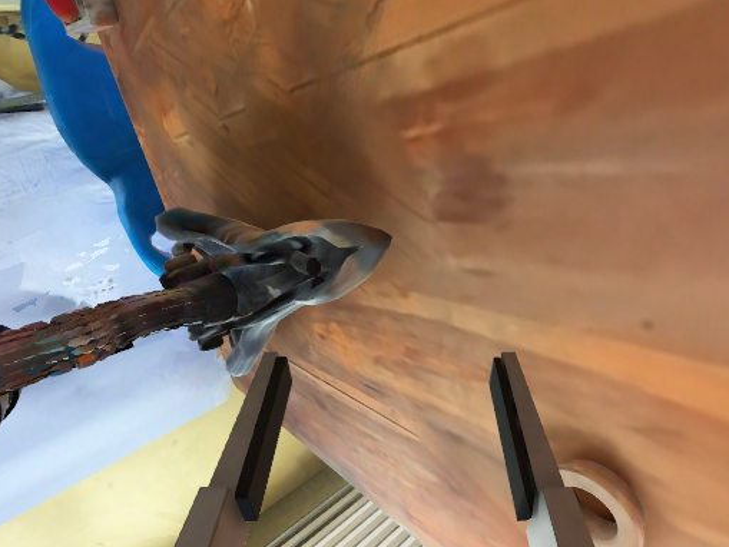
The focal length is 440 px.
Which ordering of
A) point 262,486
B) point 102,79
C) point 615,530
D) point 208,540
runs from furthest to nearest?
point 102,79 → point 615,530 → point 262,486 → point 208,540

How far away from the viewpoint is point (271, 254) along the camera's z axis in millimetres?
243

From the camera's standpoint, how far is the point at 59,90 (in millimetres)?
627

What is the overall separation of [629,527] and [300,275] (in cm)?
19.3

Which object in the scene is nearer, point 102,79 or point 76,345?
point 76,345

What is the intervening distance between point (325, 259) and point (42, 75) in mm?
627

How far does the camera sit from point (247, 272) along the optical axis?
1.024 feet

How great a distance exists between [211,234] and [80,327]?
110 millimetres

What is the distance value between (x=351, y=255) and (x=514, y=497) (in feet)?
0.365

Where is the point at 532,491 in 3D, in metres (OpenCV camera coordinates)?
(0.039, 0.050, 0.097)

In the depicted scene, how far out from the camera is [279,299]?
24.3cm

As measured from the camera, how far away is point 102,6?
41.1 cm

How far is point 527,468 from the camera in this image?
101 millimetres

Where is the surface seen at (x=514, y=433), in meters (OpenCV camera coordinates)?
(0.039, 0.041, 0.110)

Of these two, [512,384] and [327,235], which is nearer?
[512,384]

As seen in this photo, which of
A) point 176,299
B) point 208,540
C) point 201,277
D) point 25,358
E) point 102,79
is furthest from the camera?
point 102,79

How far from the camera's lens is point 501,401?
12.0cm

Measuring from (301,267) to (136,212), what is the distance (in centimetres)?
53.8

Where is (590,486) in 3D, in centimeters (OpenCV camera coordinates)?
(8.4, 7.9, 15.5)

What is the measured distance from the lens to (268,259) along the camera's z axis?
0.245m

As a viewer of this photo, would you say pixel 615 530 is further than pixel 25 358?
No

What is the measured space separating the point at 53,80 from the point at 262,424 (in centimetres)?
69.3

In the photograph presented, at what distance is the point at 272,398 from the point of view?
0.405ft
